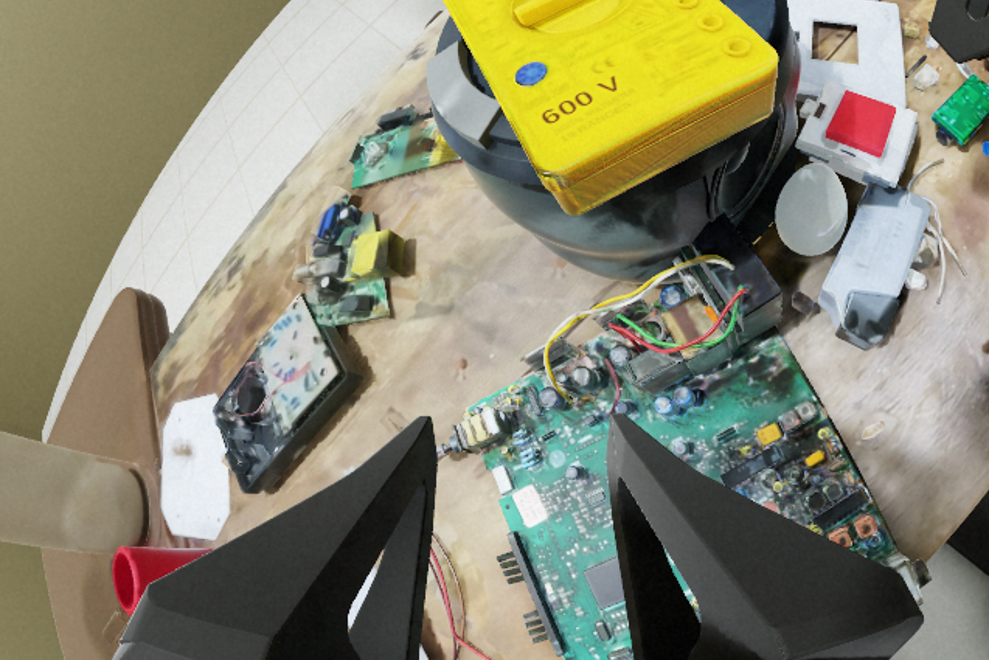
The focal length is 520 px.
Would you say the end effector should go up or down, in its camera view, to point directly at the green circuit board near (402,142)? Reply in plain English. Move the hand up.
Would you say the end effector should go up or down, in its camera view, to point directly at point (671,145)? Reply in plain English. Move the hand up.
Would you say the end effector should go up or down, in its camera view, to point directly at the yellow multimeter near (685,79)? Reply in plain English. Move the hand up.
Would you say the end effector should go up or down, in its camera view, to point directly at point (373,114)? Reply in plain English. Move the hand up.
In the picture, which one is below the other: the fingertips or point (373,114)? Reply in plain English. In the picture, the fingertips are below point (373,114).
